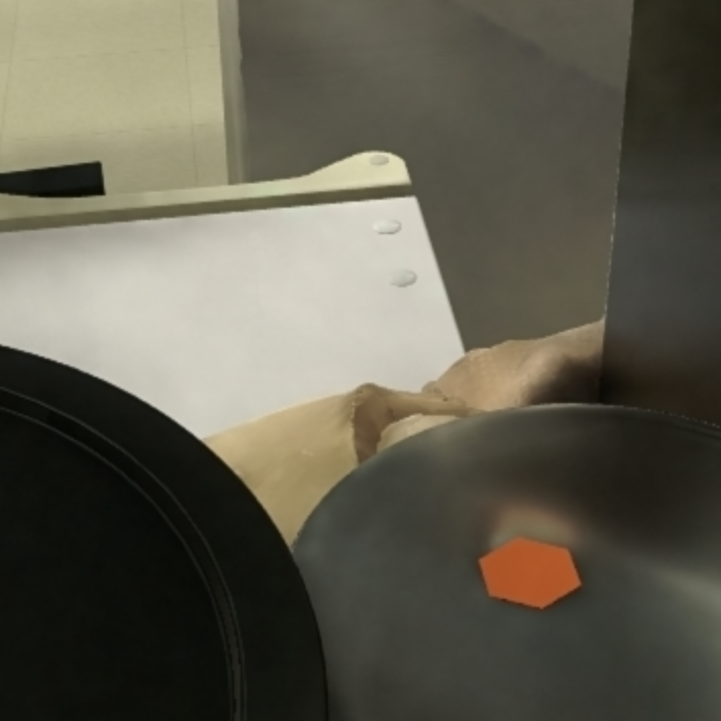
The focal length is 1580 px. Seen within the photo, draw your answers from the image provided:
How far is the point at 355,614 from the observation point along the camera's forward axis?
21.8cm

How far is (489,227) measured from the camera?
1472 mm

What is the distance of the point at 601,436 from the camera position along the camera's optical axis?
250mm

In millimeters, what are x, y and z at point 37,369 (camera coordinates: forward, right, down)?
(227, -47, 1)

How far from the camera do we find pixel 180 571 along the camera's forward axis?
0.638ft

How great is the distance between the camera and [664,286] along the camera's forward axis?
349 mm

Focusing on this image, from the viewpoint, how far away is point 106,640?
18.5 cm

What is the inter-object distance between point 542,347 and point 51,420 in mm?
231

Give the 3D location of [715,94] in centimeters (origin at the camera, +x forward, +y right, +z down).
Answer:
(30.7, 6.8, -5.1)

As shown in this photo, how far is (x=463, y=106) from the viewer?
55.10 inches

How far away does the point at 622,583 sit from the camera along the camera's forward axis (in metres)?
0.222

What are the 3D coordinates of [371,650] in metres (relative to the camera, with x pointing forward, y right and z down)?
(0.212, 0.001, 0.039)

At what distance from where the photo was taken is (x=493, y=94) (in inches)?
54.98
